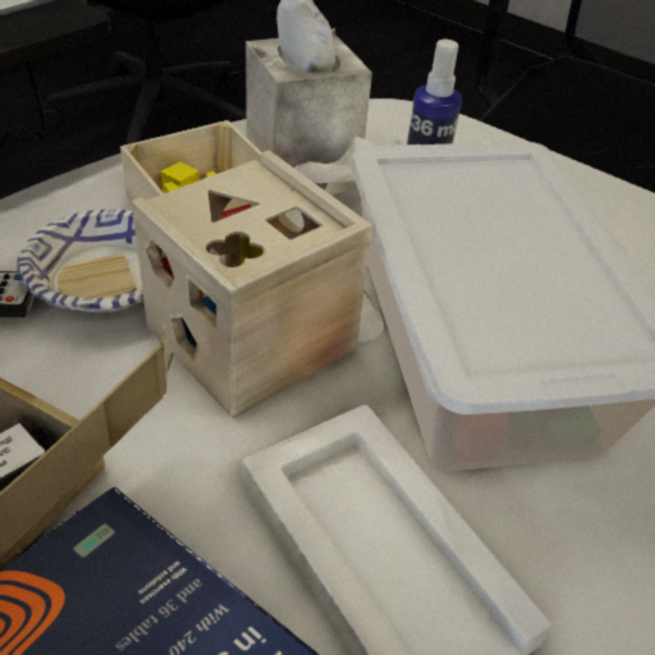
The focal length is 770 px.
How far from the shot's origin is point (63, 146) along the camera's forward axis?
235.8cm

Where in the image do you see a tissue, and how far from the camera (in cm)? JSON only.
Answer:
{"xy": [299, 46], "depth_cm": 81.9}

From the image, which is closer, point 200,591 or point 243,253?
point 200,591

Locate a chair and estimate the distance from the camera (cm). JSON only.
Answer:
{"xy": [150, 74], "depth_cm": 240.2}

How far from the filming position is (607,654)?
516 mm

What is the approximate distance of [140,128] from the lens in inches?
89.12

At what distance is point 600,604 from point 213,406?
0.336m

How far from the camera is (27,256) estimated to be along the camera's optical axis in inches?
28.37

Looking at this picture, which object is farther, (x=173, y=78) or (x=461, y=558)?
(x=173, y=78)

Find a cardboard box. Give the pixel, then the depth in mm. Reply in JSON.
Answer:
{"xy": [47, 490], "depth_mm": 402}

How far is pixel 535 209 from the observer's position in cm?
69.7

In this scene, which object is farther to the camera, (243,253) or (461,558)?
(243,253)

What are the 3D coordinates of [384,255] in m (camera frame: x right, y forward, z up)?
(0.047, 0.627, 0.059)

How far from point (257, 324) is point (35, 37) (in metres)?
0.461

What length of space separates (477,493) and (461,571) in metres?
0.085

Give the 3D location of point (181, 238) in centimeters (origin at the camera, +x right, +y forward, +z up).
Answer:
(-11.2, 58.7, 6.8)

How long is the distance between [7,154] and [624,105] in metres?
1.741

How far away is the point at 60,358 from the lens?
0.680 metres

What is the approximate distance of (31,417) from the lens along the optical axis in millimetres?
593

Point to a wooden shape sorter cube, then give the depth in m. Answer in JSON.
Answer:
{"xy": [279, 343], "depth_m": 0.624}

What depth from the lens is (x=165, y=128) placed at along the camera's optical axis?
2481mm
